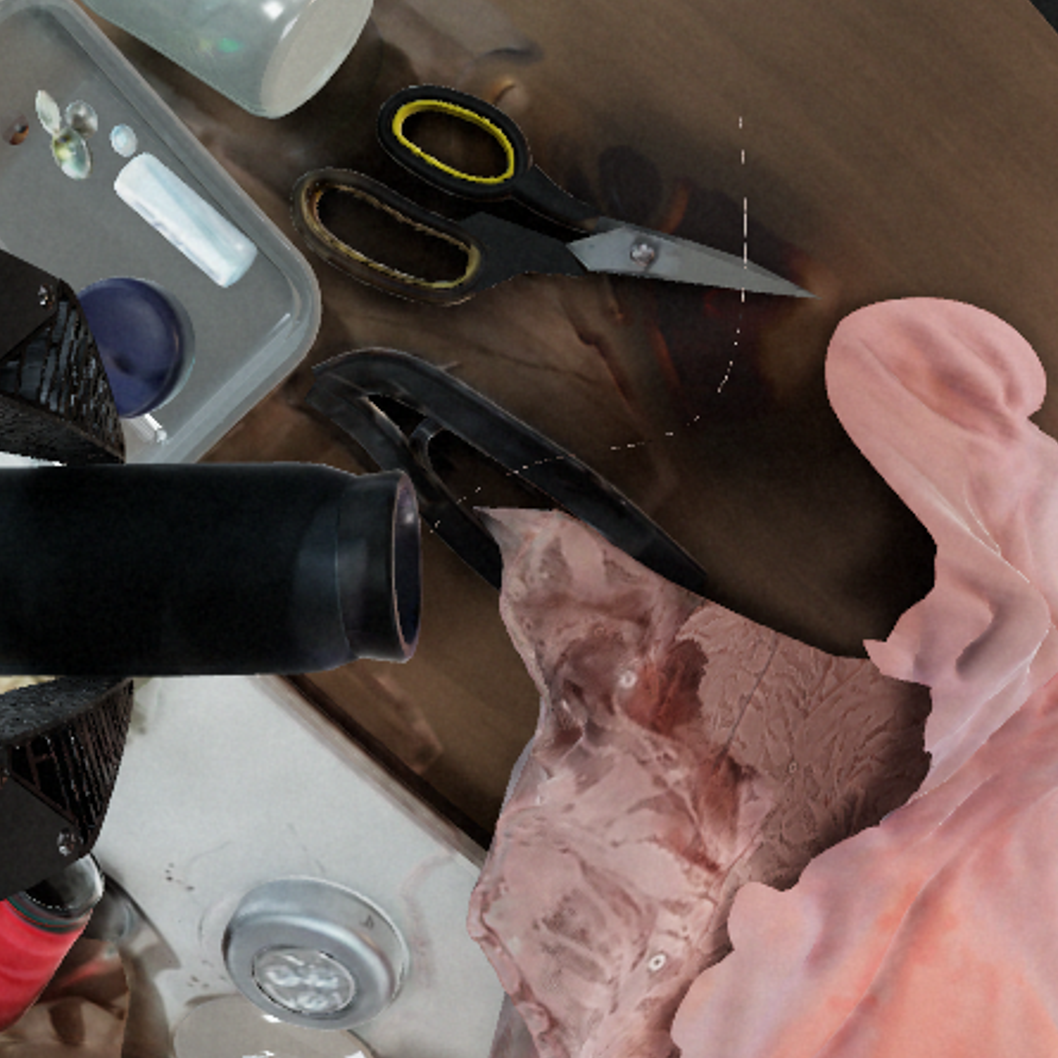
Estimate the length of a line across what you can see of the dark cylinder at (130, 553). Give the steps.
Actual size: about 4.2 cm
Opposite edges: (130, 463), (130, 677)
Apparent size = 677 - 463 = 214 px
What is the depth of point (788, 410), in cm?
32.8
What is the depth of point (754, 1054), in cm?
28.4
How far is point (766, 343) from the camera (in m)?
0.322
